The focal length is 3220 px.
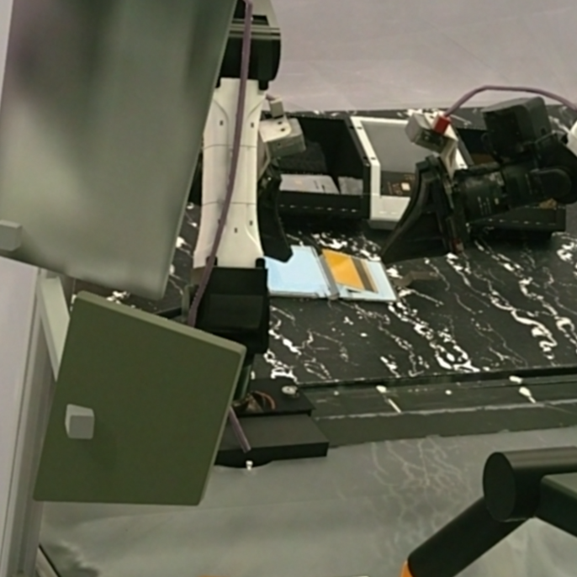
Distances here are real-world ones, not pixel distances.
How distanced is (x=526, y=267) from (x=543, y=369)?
260mm

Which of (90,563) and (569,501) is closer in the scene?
(569,501)

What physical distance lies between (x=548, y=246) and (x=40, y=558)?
3.394ft

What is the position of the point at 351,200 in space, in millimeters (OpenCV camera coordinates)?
(74, -104, 3832)

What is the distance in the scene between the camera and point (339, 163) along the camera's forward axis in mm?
3961

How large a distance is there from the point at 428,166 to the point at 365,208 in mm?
156

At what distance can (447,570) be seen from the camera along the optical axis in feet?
8.99

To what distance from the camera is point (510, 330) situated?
12.078 feet

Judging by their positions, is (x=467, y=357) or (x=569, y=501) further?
(x=467, y=357)

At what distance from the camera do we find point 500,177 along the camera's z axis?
12.102 ft

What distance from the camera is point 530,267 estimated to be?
3843mm

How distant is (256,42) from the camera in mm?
3339

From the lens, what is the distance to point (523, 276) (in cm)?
381.7

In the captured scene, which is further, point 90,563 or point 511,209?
point 511,209

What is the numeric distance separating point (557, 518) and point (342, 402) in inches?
33.37

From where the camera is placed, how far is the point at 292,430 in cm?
335.1

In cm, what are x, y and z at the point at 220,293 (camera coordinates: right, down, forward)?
(-7.0, 0.6, 331.4)
